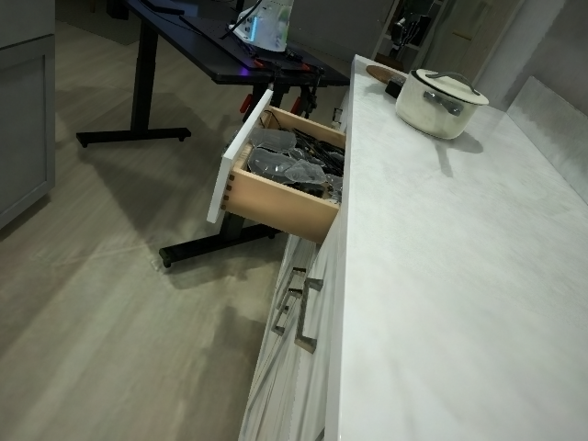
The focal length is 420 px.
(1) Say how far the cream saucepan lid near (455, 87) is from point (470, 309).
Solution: 2.4 ft
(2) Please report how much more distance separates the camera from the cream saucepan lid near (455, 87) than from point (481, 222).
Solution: 1.0 ft
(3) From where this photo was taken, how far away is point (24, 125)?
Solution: 4.7 ft
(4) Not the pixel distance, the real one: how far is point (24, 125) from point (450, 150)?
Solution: 4.6 ft
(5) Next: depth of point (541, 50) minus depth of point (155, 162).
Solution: -2.4 ft
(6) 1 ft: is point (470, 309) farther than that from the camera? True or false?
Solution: true
